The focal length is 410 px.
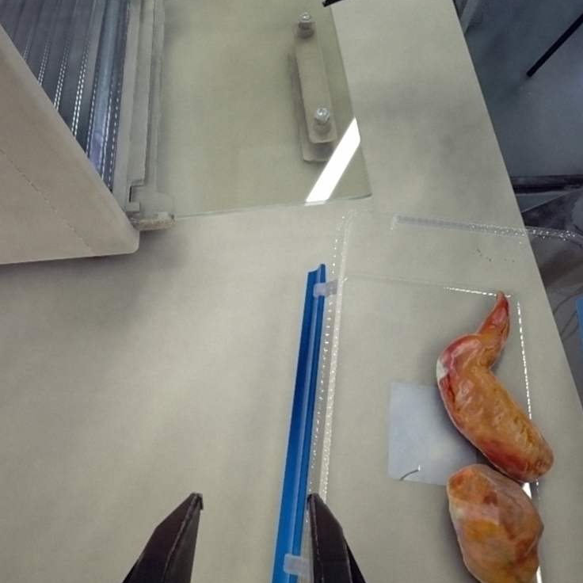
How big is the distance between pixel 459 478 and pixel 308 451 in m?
0.078

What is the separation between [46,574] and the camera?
0.195 m

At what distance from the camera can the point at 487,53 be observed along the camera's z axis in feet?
4.891

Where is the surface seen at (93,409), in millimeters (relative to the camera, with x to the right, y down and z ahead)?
(-109, 65, 225)

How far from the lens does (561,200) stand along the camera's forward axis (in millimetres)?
433

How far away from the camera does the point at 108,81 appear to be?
0.907 ft

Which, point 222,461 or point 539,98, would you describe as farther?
point 539,98

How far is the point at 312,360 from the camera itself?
0.607ft

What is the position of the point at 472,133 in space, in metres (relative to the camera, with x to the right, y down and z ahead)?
(0.137, -0.120, 0.307)

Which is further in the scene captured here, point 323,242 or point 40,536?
point 323,242

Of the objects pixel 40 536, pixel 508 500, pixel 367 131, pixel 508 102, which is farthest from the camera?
pixel 508 102

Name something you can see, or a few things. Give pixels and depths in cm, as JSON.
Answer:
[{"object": "curved orange-brown food", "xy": [476, 391], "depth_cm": 20.5}]

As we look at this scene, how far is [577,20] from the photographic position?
4.244 feet

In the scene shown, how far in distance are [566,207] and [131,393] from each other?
0.448 m

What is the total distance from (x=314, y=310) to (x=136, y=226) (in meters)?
0.119

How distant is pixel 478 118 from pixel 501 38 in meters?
1.600

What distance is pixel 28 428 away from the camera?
0.220m

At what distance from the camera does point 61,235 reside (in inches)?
8.53
